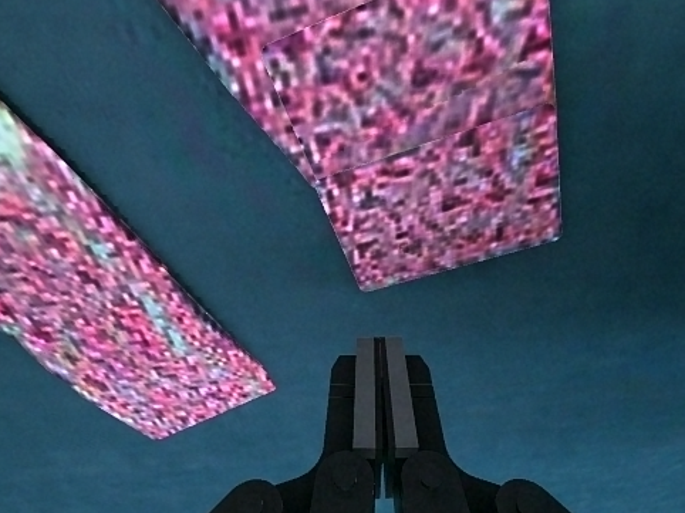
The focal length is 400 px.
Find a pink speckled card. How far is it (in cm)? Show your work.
Location: (397, 219)
Edge pixels: (339, 241), (558, 169)
Size in pixels = sqrt((558 - 339)^2 + (241 - 169)^2) = 231 px
Actual size ≈ 8.6 cm
Depth = focal length * actual size / size in pixels = 400 * 8.6 / 231 = 14.9 cm
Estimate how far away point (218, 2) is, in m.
0.12
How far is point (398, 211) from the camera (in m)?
0.15
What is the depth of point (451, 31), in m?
0.12
